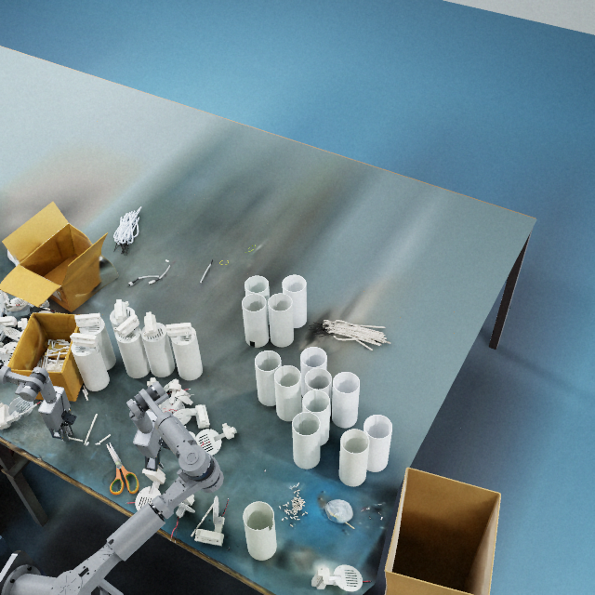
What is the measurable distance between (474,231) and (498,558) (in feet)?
4.31

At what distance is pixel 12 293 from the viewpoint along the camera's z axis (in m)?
2.63

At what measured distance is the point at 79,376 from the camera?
2498 millimetres

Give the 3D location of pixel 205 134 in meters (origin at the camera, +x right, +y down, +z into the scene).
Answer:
(-0.437, -0.778, 3.512)

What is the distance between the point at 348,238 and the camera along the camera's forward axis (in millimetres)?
3006

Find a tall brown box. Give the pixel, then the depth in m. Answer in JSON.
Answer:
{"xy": [436, 534], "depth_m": 2.363}

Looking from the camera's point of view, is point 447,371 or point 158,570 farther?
point 158,570

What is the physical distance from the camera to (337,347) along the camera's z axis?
262.4cm

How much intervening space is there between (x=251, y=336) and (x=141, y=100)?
1714 mm

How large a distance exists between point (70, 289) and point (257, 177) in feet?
3.34

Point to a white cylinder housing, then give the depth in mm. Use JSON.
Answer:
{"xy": [279, 313], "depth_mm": 2495}

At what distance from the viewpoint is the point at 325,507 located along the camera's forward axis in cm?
219.6

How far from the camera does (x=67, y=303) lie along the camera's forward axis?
2723 mm

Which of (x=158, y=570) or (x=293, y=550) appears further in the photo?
(x=158, y=570)

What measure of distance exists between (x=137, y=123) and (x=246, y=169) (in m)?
0.67

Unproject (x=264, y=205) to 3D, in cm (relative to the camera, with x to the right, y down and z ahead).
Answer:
(-14.1, -39.2, 315.2)

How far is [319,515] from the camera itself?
7.198 feet

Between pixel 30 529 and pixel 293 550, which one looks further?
pixel 30 529

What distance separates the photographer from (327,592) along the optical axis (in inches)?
80.31

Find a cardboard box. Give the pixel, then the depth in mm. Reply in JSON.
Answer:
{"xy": [45, 265], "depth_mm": 2855}
